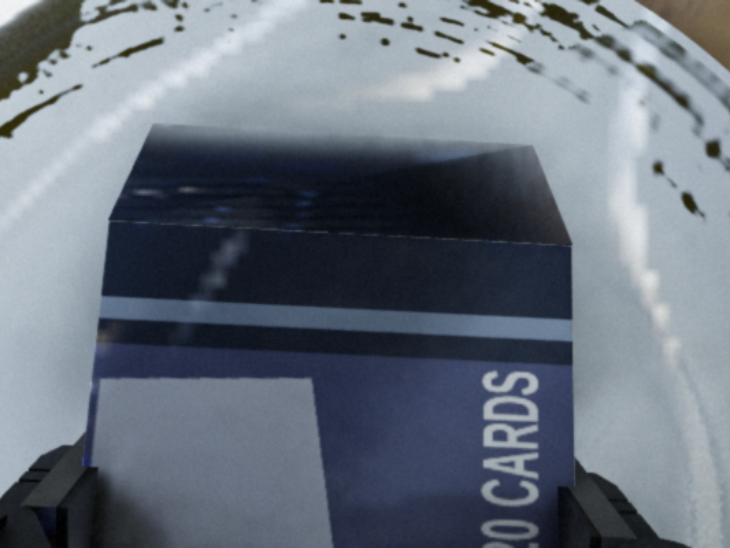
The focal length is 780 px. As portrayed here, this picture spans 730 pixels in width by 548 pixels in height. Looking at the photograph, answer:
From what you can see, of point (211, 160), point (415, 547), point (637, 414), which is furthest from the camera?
point (637, 414)

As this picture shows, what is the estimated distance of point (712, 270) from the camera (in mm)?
184

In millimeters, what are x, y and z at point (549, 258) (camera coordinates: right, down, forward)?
(31, -3, 132)

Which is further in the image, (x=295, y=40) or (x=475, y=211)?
(x=295, y=40)

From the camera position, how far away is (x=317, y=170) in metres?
0.147

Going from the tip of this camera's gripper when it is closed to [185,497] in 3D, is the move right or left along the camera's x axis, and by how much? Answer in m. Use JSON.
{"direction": "left", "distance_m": 0.021}

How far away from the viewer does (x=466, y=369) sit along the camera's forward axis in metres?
0.127

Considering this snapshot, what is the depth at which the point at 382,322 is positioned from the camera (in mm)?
128

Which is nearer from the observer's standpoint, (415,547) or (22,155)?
(415,547)

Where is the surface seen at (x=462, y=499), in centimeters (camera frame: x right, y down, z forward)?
(1.5, 3.5, 12.3)

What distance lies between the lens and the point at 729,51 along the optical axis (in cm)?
20.0

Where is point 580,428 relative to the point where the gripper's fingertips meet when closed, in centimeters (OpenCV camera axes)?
(5.6, -0.3, 3.2)

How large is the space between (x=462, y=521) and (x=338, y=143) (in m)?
0.076

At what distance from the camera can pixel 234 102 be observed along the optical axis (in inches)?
7.49

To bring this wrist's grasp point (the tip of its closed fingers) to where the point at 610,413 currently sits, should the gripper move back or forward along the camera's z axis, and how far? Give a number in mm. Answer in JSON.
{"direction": "forward", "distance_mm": 33}

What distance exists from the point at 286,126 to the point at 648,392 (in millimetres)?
106

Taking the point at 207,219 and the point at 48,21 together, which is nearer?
the point at 207,219

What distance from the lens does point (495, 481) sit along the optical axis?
0.124 metres

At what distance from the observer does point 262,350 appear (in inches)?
4.95

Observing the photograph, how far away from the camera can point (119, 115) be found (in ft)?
0.615

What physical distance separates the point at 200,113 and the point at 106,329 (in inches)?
3.17

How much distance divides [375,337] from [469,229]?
0.025 meters

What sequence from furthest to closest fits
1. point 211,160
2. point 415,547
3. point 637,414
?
point 637,414, point 211,160, point 415,547

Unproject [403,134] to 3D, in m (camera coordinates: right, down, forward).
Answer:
(0.009, -0.034, 0.191)

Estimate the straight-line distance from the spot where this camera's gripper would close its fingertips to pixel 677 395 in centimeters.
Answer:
8.6

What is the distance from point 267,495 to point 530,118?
0.114m

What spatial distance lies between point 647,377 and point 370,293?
87mm
